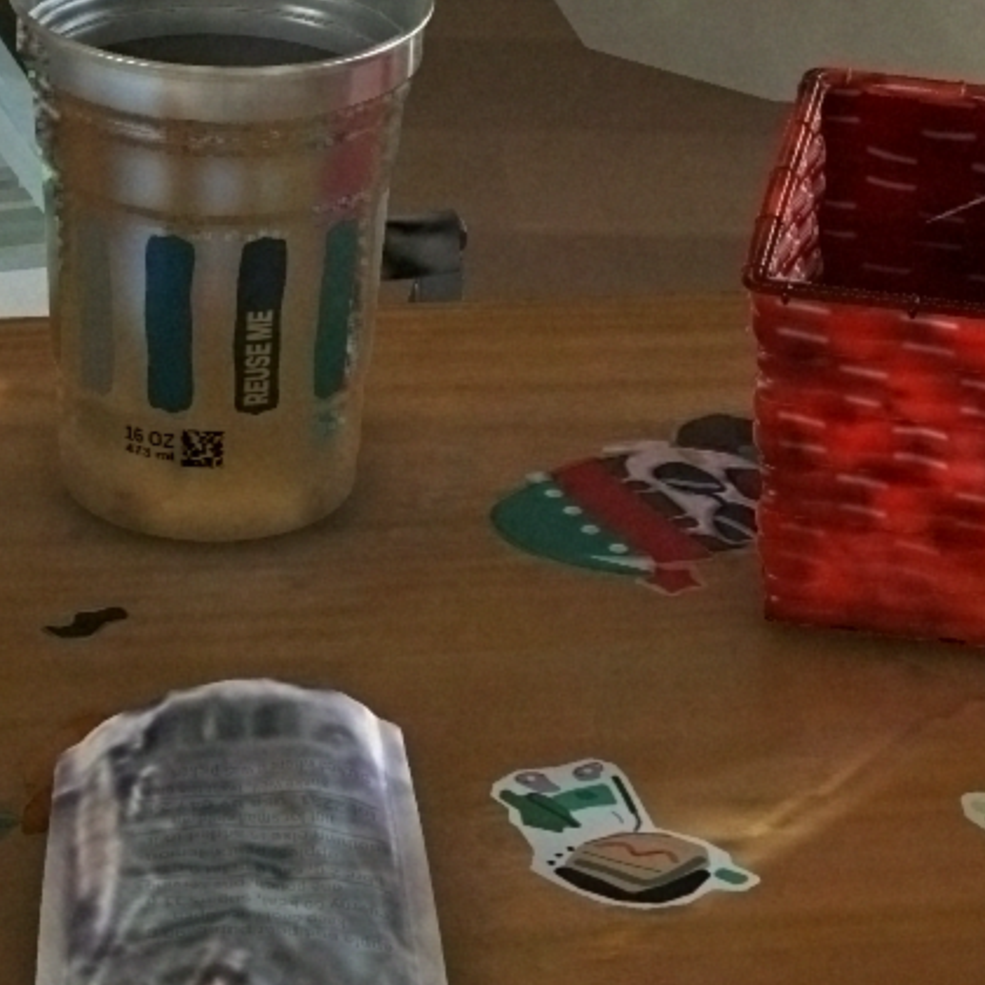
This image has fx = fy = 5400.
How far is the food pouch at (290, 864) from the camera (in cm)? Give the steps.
Physical size ≈ 7.8 cm
Opposite edges: (45, 864), (429, 864)
Size in pixels = 429 − 45 = 384 px
Depth = focal length × physical size / size in pixels = 5400 × 7.8 / 384 = 109.7 cm
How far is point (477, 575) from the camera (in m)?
1.238
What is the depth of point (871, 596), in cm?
121.3
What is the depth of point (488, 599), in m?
1.228
